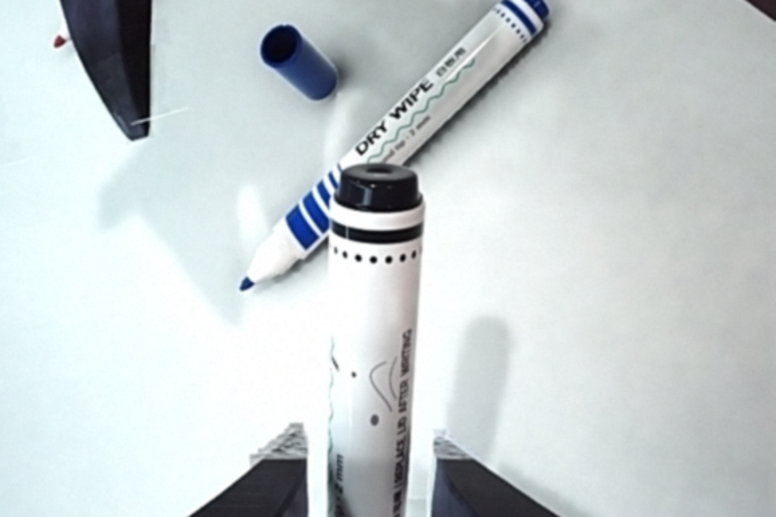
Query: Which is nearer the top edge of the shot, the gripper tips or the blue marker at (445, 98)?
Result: the blue marker at (445, 98)
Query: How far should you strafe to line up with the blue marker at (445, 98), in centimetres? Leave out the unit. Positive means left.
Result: -2.7
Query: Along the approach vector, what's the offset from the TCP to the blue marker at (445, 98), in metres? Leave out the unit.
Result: 0.126
